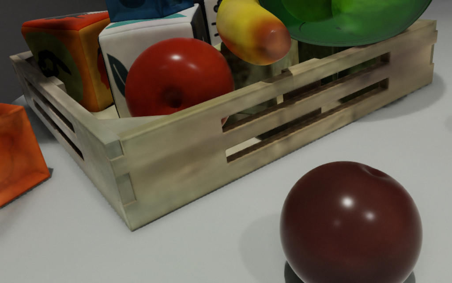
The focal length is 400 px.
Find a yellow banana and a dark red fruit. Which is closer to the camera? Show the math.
Yellow banana: pixel (257, 35), depth ≈ 22.8 cm
Dark red fruit: pixel (363, 208), depth ≈ 13.2 cm
Comparison: 13.2 < 22.8
Answer: dark red fruit
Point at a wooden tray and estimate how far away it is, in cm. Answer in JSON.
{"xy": [201, 152], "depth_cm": 22.5}
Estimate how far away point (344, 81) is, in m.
0.280
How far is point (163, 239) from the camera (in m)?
0.206
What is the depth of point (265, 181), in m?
0.242
